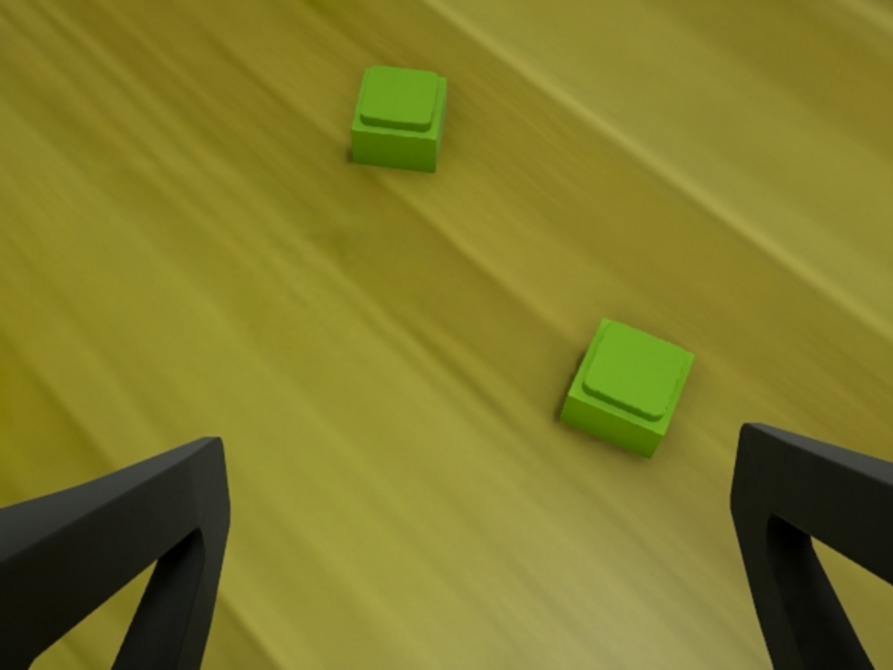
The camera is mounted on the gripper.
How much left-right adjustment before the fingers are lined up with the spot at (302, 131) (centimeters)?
6.1 cm to the left
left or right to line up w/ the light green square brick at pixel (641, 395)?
Right
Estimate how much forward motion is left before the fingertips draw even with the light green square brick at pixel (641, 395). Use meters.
0.136 m
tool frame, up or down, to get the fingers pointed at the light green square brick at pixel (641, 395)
Down
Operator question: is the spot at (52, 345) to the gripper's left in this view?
Yes
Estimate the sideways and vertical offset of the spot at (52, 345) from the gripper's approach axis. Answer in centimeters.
13.7 cm to the left and 5.9 cm down
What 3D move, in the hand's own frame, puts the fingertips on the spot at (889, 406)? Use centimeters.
14.4 cm to the right, 7.8 cm down and 15.9 cm forward
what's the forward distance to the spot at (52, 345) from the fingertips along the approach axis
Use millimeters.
169 mm
